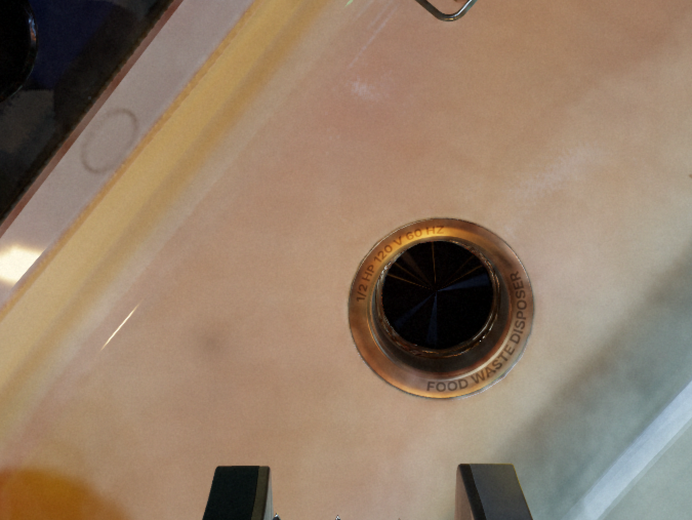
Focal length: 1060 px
Q: What's the camera's distance to the sink drain near (448, 318)? Use a full sentence.
A: The depth of the sink drain near (448, 318) is 711 mm.
Q: From where this photo was taken, how far away is the spot at (441, 298)? Use a full sentence.
A: From where the picture was taken, the spot at (441, 298) is about 710 mm away.
Q: Estimate how far the spot at (72, 52) lies from the wire sponge holder near (436, 13) in the physical scene. Use a full sentence.
A: The distance separating the wire sponge holder near (436, 13) and the spot at (72, 52) is roughly 163 mm.
Q: how much further back is the spot at (476, 364) compared to the wire sponge holder near (436, 13)
Use a full sentence.
A: Relative to the wire sponge holder near (436, 13), the spot at (476, 364) is further back by 197 mm.
Q: How much distance separates the camera from the spot at (372, 351)? Use a full sentence.
A: The range from the camera to the spot at (372, 351) is 665 mm.
Q: I want to know how far the sink drain near (448, 318) is from the spot at (372, 351). Use a full sentence.
A: The distance separating the sink drain near (448, 318) and the spot at (372, 351) is roughly 71 mm.
Q: In this image, is the spot at (1, 1) over 200 mm away from the camera?
A: Yes.
